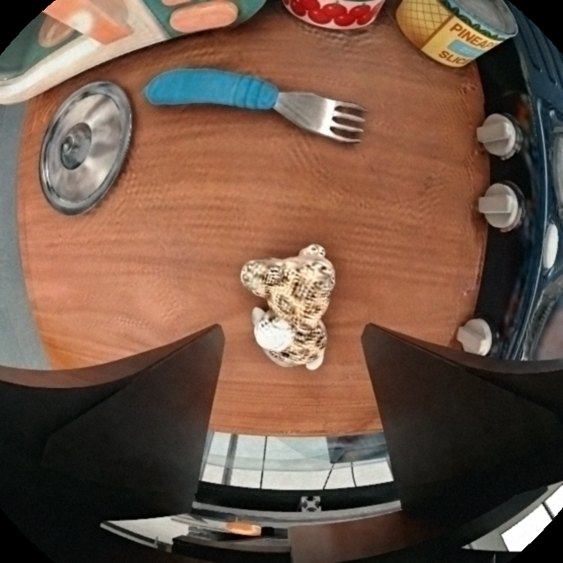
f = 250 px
<question>What distance is the white stove button at 549,256 from the camera at (cm)?</question>
<answer>About 9.1 centimetres from the camera.</answer>
<question>What distance is the small spotted animal toy at 283,338 from the camera at (cm)?</question>
<answer>About 11.6 centimetres from the camera.</answer>
<question>What distance is the silver pot lid at 81,182 from the camera at (cm)?</question>
<answer>About 12.0 centimetres from the camera.</answer>
<question>What distance is the stove knob at 495,139 from the camera at (cm)?</question>
<answer>About 9.6 centimetres from the camera.</answer>
